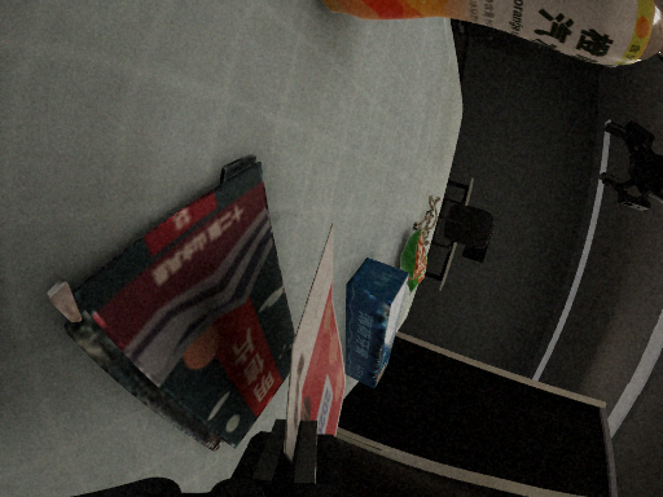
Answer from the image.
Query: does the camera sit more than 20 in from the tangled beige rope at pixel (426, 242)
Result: Yes.
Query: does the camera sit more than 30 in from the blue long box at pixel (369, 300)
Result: No.
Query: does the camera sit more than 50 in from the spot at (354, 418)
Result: No.
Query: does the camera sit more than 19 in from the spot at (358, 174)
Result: No.
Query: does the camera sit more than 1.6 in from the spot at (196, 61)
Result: Yes.
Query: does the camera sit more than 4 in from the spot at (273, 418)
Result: Yes.
